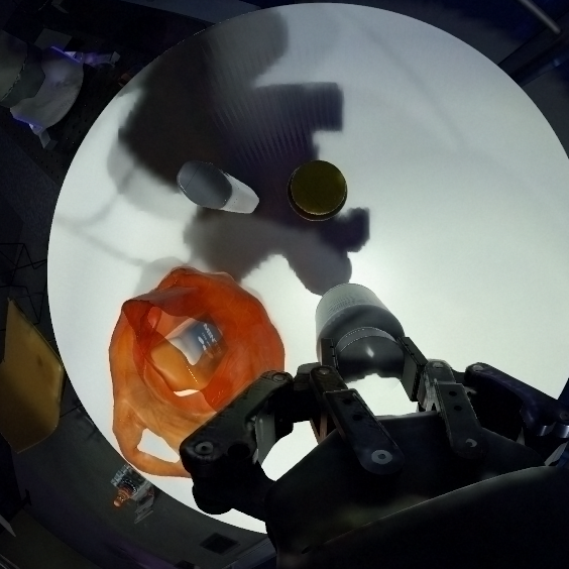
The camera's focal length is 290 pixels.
Range to pixel x=419, y=254?
Answer:
Close to 30.9 cm.
Depth to pixel x=26, y=126, please.
Answer:
The camera is 42.1 cm from pixel x=26, y=126.
So how far away from us is the white shampoo bottle at pixel x=250, y=203 in this picture?
Answer:
The depth is 27.0 cm.
From where this photo was taken, how far away is the yellow chair at pixel x=30, y=368?
Answer:
Roughly 85.1 cm from the viewpoint.
